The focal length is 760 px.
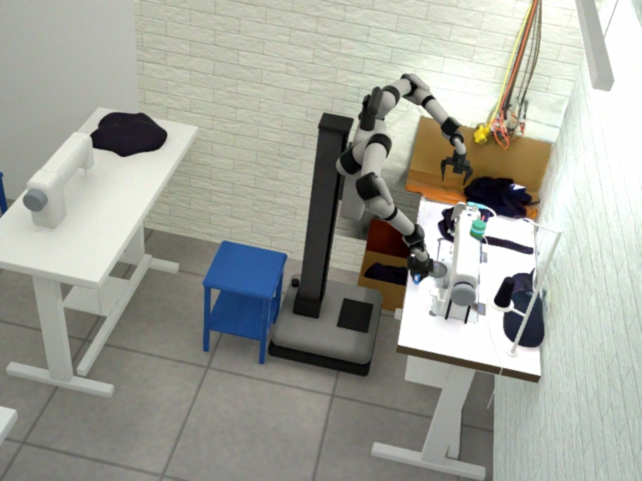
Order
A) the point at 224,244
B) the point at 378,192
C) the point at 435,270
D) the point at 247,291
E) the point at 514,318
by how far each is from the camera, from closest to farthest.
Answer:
the point at 378,192 < the point at 514,318 < the point at 435,270 < the point at 247,291 < the point at 224,244

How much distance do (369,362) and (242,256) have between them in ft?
2.55

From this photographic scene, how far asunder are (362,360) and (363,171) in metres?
1.12

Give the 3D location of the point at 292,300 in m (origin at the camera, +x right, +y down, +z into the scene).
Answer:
(-0.140, 0.291, 3.682)

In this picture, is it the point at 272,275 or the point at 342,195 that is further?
the point at 272,275

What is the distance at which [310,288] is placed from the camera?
3.53 meters

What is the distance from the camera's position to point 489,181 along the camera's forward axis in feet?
11.68

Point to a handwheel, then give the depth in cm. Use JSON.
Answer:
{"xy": [465, 292], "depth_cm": 273.8}

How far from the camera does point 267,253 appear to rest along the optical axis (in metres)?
3.53

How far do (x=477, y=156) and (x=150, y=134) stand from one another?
1536 millimetres

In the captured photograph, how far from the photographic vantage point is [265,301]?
10.952ft

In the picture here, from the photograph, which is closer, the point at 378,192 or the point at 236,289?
the point at 378,192

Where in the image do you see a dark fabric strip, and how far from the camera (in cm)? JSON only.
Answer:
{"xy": [494, 242], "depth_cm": 329.0}

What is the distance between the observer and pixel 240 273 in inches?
133.87

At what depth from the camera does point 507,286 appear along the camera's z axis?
8.635 feet

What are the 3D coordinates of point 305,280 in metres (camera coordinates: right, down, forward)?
(-0.071, 0.183, 3.500)

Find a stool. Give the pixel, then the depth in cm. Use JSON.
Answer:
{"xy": [236, 278], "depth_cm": 337.2}

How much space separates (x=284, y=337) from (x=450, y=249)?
877mm

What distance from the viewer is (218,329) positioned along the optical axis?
3513 millimetres

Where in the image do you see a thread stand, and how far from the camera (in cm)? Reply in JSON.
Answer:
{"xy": [511, 353], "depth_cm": 278.0}

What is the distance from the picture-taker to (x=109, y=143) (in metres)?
3.49
